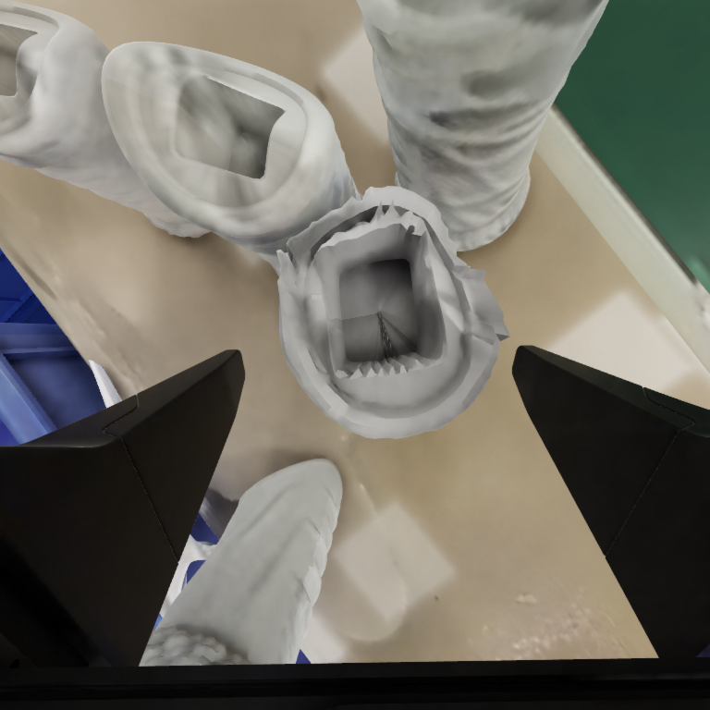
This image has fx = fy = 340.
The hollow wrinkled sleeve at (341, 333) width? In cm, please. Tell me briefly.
5.1 cm or so.
